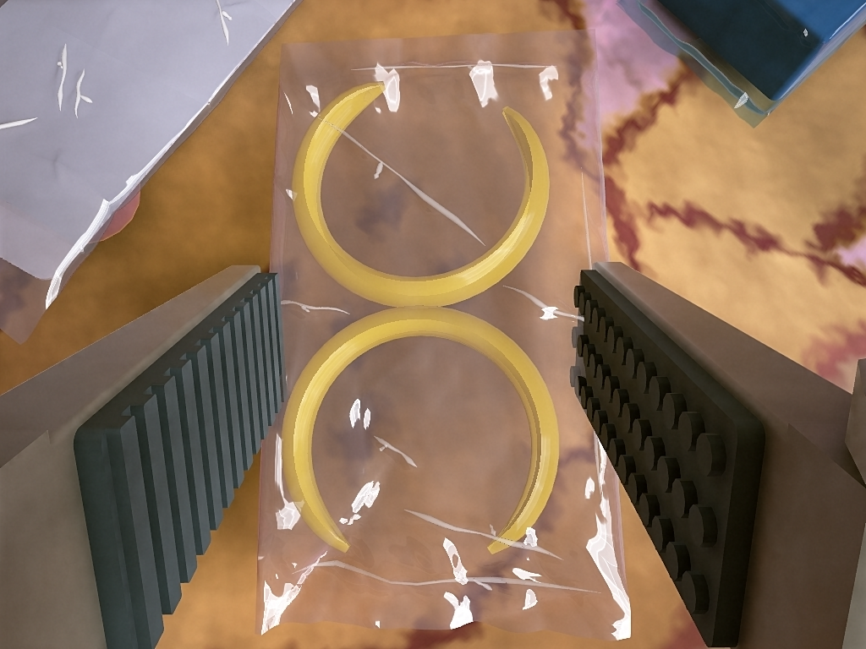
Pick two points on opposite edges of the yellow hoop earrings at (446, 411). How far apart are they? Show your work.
True size ≈ 9.1 cm
Opposite edges: (442, 629), (454, 34)
Size in the image = √((454 - 442)² + (629 - 34)²) = 595 px
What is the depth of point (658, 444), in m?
0.06
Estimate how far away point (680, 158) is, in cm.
12.0
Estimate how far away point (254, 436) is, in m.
0.09
